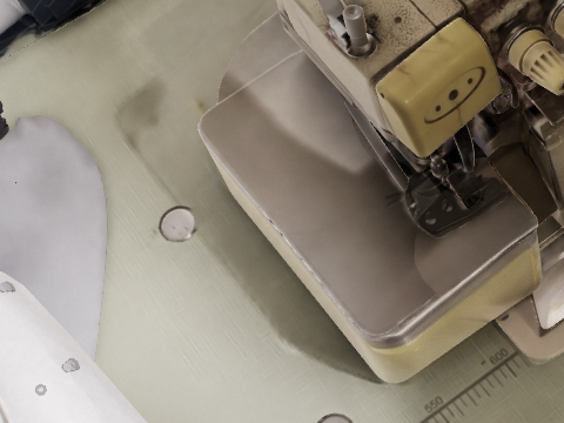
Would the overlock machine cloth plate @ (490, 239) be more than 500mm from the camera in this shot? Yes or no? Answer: Yes.
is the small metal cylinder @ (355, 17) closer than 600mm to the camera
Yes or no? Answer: No.
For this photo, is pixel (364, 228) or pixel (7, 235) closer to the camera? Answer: pixel (364, 228)
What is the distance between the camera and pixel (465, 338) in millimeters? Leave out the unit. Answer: 927
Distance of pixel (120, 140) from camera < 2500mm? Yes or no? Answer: Yes.
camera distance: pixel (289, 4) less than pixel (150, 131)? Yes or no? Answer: Yes.
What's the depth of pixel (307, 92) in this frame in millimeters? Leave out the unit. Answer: 923
